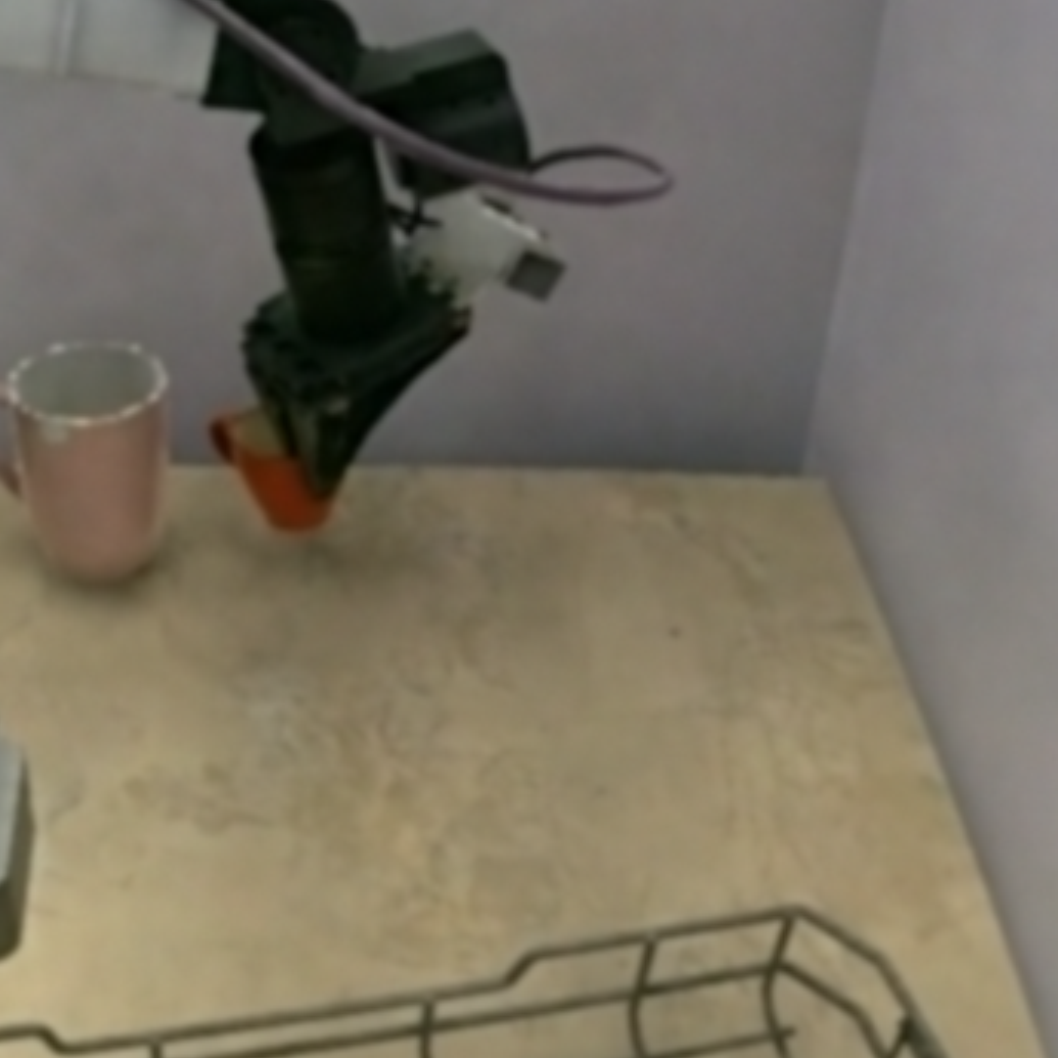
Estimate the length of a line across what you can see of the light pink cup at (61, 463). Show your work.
Real size ≈ 12.5 cm
Opposite edges: (61, 347), (61, 573)
Size in the image = 573 - 347 = 226 px
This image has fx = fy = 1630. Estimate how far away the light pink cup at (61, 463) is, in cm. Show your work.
Distance = focal length · real size / size in the image = 1630 · 12.5 / 226 = 90.2 cm
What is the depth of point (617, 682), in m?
0.840
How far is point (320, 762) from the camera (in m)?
0.790
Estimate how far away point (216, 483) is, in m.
0.961
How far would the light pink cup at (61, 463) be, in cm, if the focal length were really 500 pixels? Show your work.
Distance = focal length · real size / size in the image = 500 · 12.5 / 226 = 27.7 cm
